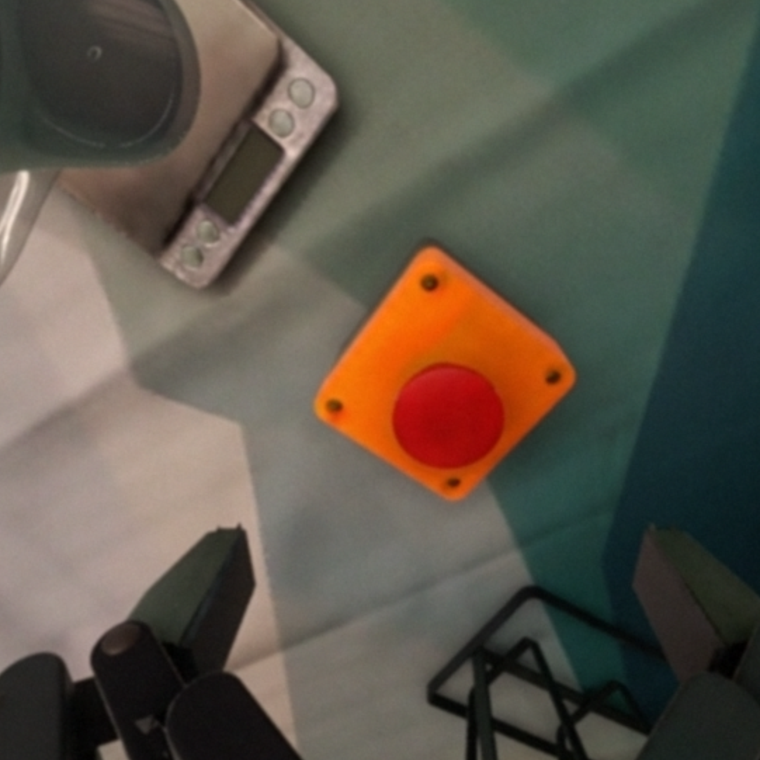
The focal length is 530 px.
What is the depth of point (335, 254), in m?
0.248
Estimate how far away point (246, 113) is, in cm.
20.8
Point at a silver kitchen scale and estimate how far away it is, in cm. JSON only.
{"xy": [252, 122], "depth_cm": 21.1}
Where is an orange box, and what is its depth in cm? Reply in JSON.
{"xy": [430, 354], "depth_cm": 20.3}
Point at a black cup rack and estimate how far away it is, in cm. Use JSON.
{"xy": [566, 728], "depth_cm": 27.5}
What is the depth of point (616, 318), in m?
0.262
